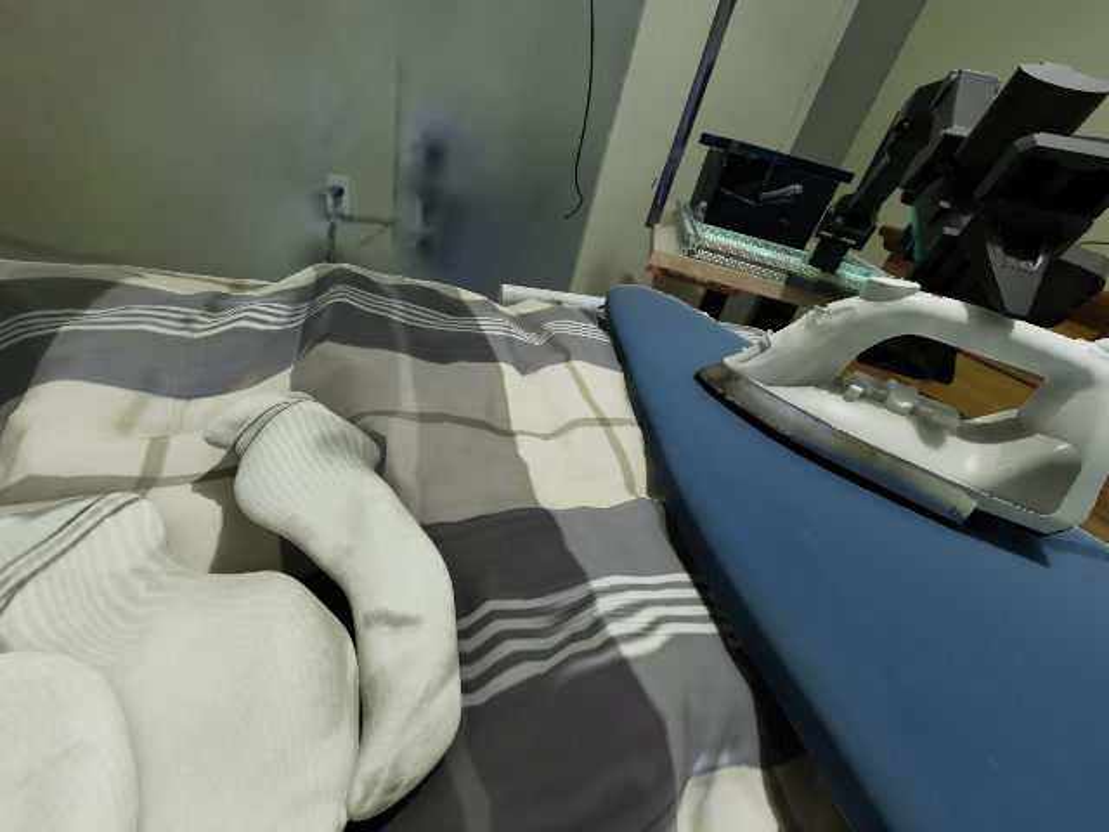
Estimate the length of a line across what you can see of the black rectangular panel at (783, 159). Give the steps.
Actual size ≈ 38.6 cm
Edges: (700, 137), (852, 178)
Size in the image = √((852 − 700)² + (178 − 137)²) = 157 px
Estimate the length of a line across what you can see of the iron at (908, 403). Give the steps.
Actual size ≈ 13.8 cm
Edges: (877, 493), (945, 298)
Size in the image = √((945 − 877)² + (493 − 298)²) = 207 px
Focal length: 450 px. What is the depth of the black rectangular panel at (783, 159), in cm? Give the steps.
Depth = focal length × actual size ÷ size in the image = 450 × 38.6 ÷ 157 = 110.6 cm
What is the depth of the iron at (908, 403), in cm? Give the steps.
Depth = focal length × actual size ÷ size in the image = 450 × 13.8 ÷ 207 = 30.0 cm
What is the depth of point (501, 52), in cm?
139.7
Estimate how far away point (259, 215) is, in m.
1.388
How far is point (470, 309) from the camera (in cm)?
47.3
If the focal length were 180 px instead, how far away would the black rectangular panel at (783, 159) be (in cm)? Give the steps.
Depth = focal length × actual size ÷ size in the image = 180 × 38.6 ÷ 157 = 44.3 cm
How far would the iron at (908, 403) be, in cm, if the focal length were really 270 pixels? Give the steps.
Depth = focal length × actual size ÷ size in the image = 270 × 13.8 ÷ 207 = 18.0 cm
